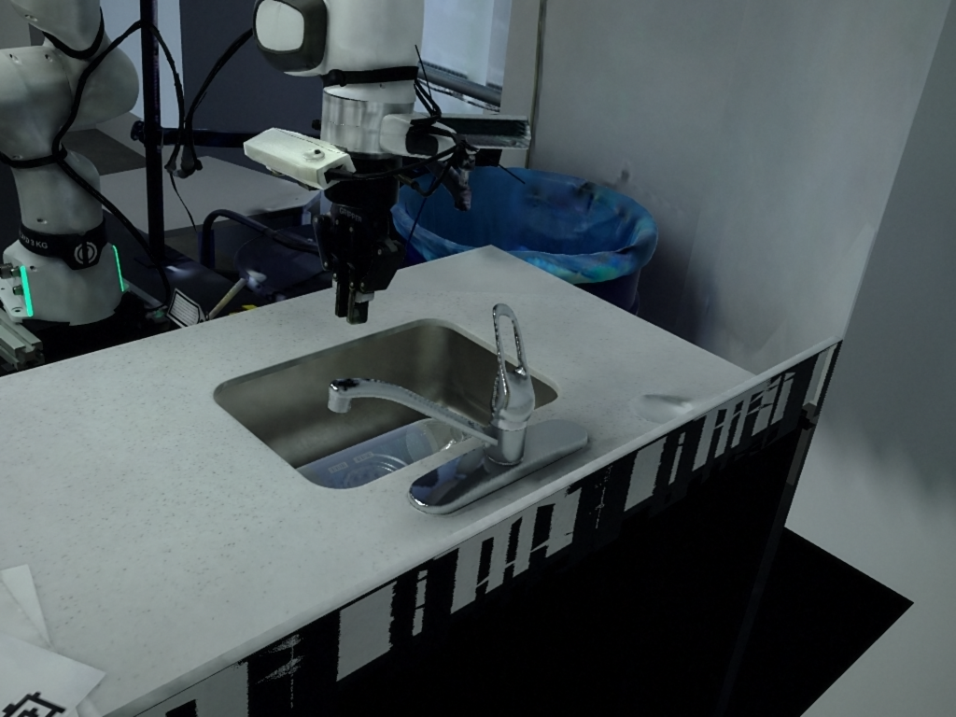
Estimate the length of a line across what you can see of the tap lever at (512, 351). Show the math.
Actual size ≈ 12.0 cm
Edge pixels: (511, 421), (514, 314)
Size in the image = √((514 - 511)² + (421 - 314)²) = 107 px
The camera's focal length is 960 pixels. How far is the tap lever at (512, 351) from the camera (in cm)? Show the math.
Distance from the camera = focal length × actual size / size in the image = 960 × 12.0 / 107 = 107.7 cm
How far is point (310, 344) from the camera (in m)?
1.274
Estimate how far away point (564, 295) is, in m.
1.491
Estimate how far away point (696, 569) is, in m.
1.463
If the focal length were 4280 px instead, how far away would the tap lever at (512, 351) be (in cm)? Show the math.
Distance from the camera = focal length × actual size / size in the image = 4280 × 12.0 / 107 = 480.0 cm
